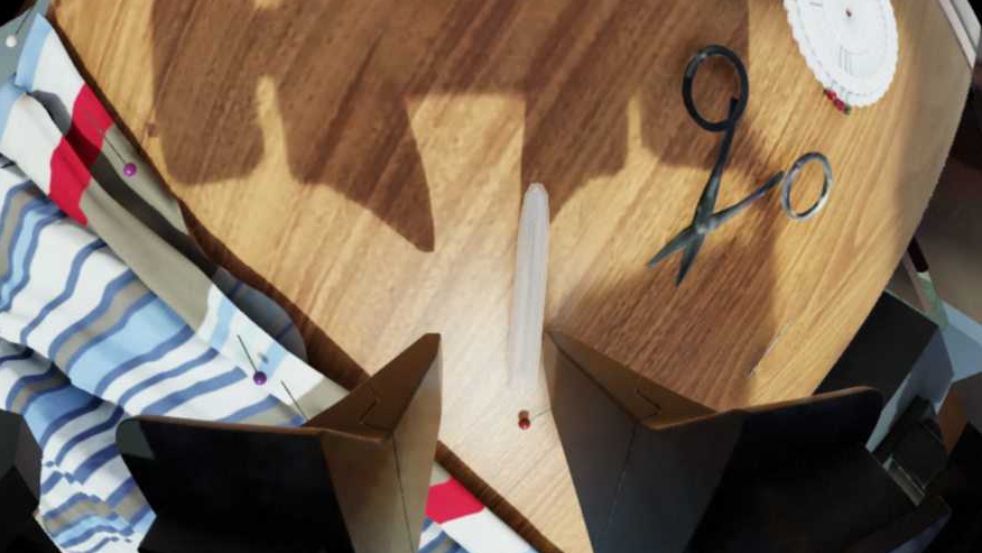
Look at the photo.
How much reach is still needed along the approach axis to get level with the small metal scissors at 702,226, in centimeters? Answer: 2.8 cm.
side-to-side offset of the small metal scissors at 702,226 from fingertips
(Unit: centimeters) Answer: Right: 7.2 cm.
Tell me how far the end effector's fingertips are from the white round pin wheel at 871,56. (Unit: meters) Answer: 0.193 m.
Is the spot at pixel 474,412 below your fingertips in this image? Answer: Yep.
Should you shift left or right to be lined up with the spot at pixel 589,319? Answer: Right.
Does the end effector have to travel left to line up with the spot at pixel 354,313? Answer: Yep.
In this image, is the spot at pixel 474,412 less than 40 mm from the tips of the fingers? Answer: Nope.
